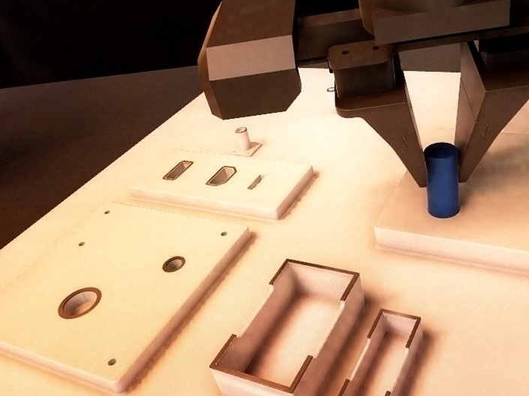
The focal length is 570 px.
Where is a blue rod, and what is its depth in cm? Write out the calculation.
Position in the image: (441, 184)
Opposite edges: (439, 142), (445, 218)
Size in the image = √((445 - 439)² + (218 - 142)²) = 76 px
Real size ≈ 3.9 cm
Depth = focal length × real size / size in the image = 570 × 3.9 / 76 = 29.2 cm
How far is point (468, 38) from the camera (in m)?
0.218
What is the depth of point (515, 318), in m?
0.246
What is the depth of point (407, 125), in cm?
23.5
